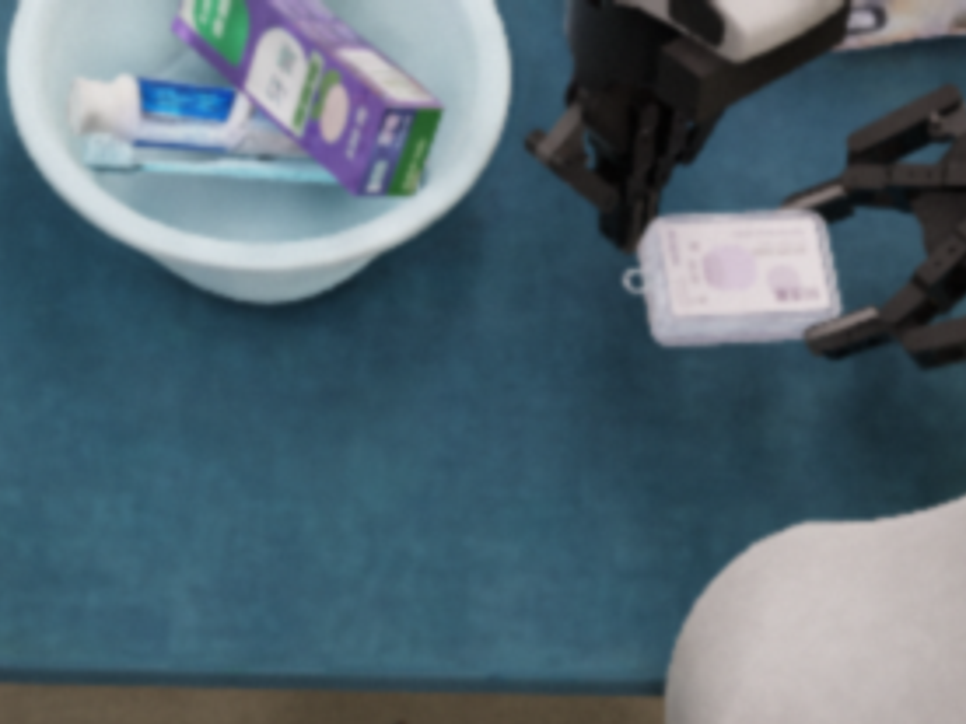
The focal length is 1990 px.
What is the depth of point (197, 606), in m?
0.980
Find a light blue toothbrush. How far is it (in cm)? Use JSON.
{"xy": [117, 155], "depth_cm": 101.6}
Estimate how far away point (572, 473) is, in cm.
103.0
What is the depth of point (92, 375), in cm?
103.4
